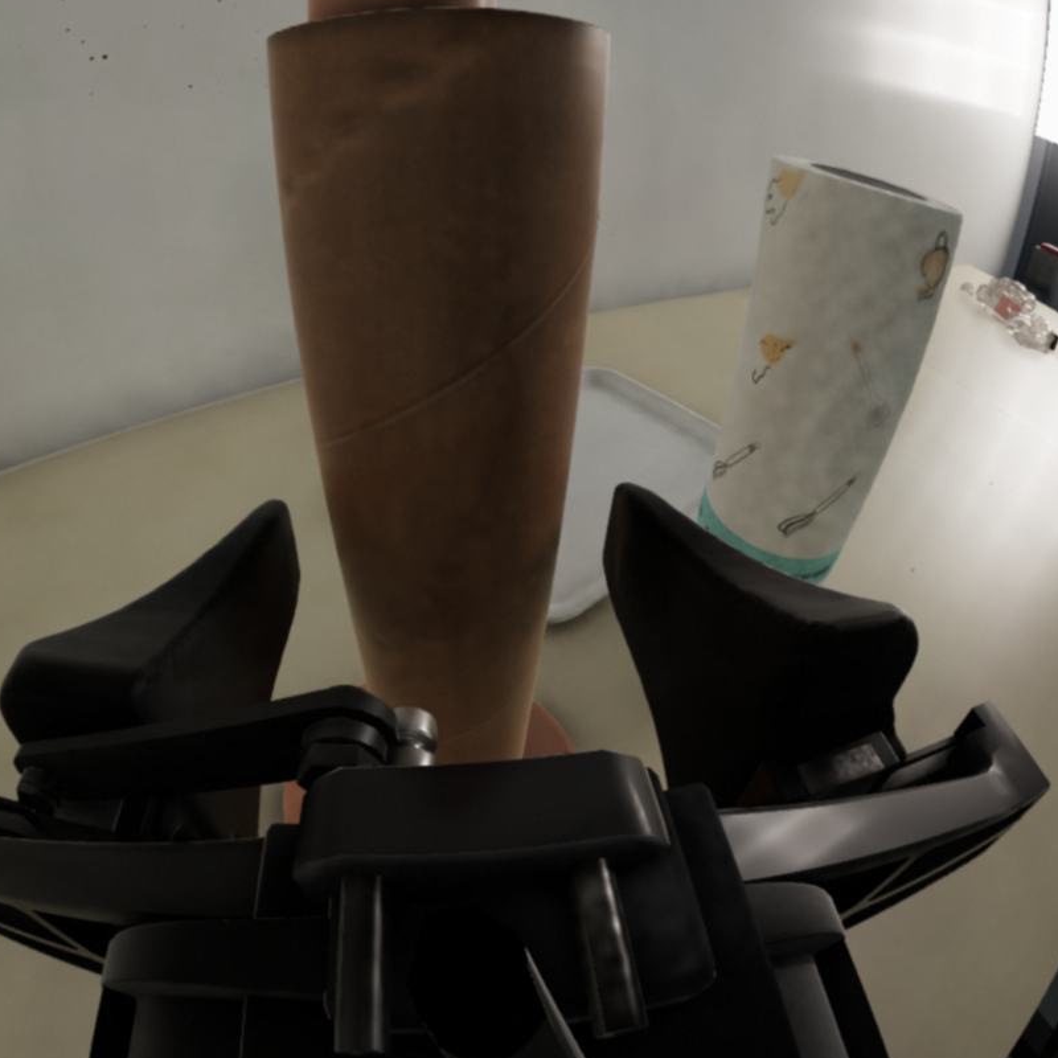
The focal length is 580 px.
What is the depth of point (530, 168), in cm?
6.2
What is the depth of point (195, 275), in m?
0.428
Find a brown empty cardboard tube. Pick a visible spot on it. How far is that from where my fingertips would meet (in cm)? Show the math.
Where the fingertips would meet: at (445, 535), depth: about 12.4 cm
Brown empty cardboard tube: at (430, 159), depth: about 5.9 cm
Ahead = object depth - fingertip depth = 5.9 - 12.4 = -6.5 cm
Right of the fingertips: about 0.1 cm
Down from the fingertips: about -4.8 cm
Distance = sqrt(ahead^2 + right^2 + down^2) = sqrt((-6.5)^2 + 0.1^2 + (-4.8)^2) = 8.1 cm
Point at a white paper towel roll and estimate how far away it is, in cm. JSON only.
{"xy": [807, 419], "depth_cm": 20.1}
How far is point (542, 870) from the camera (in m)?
0.026
